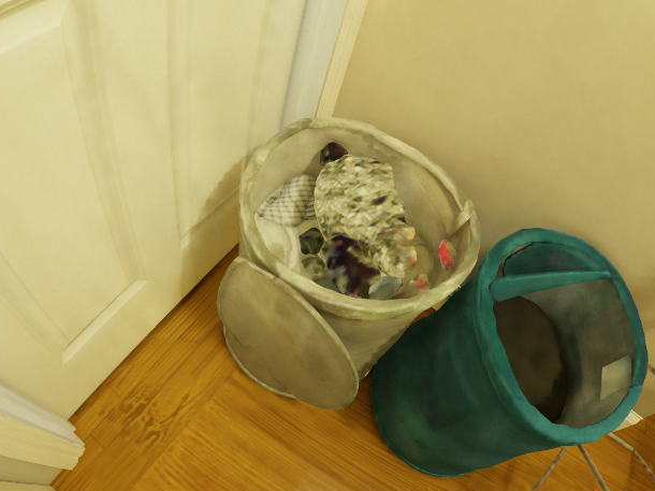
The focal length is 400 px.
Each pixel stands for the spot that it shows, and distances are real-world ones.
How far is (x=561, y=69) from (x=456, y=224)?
1.183ft

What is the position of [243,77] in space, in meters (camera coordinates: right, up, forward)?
(-0.145, 0.294, 0.648)

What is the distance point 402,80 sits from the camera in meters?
0.775

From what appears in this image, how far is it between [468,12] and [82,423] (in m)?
1.184

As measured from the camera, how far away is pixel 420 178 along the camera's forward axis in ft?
2.758

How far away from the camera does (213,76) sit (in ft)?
1.875

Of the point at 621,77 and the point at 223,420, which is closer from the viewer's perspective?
the point at 621,77

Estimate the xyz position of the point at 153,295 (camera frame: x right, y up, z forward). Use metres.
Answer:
(-0.385, -0.113, 0.821)

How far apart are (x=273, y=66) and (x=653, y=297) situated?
1000mm

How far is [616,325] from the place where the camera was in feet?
2.338

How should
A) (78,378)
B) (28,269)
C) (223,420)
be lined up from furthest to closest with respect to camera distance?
(223,420)
(78,378)
(28,269)

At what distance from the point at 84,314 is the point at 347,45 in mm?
717

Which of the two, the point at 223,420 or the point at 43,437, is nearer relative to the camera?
the point at 43,437

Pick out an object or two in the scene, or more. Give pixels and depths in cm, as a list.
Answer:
- off-white hamper (331, 343): 57.5 cm
- teal hamper (451, 416): 65.2 cm
- patterned clothing (341, 184): 76.6 cm

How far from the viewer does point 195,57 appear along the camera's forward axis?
50.6cm

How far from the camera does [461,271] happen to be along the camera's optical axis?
64.7 centimetres

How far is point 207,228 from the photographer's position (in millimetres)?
886

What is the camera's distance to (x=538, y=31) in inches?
22.19
